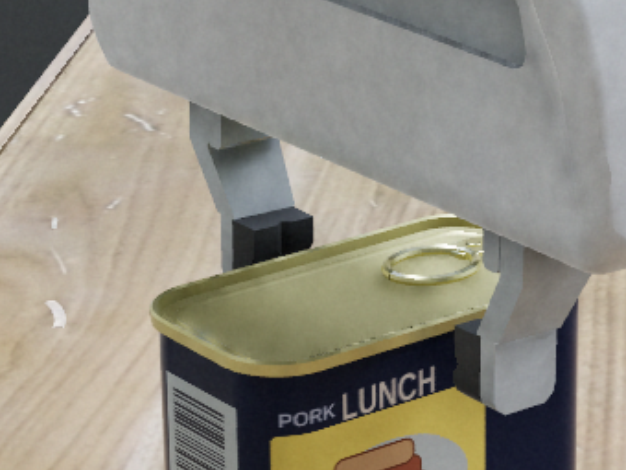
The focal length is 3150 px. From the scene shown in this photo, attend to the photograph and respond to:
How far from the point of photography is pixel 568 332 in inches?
29.21

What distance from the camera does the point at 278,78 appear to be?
719 mm

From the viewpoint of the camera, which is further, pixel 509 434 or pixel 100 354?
pixel 100 354

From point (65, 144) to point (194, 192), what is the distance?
0.225 ft

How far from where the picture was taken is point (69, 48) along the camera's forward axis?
1.20m

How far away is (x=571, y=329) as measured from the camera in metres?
0.74

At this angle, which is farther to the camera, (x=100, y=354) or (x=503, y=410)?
(x=100, y=354)

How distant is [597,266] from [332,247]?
0.424ft

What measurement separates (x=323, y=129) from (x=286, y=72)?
0.02 metres

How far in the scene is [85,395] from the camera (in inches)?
34.81

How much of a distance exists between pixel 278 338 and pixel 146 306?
9.26 inches

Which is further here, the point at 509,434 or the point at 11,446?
the point at 11,446

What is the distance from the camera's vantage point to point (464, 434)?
0.73 metres

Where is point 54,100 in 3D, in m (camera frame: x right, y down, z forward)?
(-0.093, -0.048, 1.132)

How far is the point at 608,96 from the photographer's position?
24.61 inches

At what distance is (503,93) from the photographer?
2.141 ft

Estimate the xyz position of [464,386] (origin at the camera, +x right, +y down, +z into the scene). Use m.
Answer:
(0.034, 0.034, 0.700)

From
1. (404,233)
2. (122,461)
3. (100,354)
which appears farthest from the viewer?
(100,354)

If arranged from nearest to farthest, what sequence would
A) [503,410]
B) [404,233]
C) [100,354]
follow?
[503,410] → [404,233] → [100,354]

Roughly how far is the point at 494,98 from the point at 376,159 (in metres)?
0.05

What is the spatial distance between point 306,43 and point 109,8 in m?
0.08

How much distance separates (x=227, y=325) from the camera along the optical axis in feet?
2.37

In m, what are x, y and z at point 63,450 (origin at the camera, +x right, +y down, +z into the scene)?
(-0.067, 0.058, 0.850)
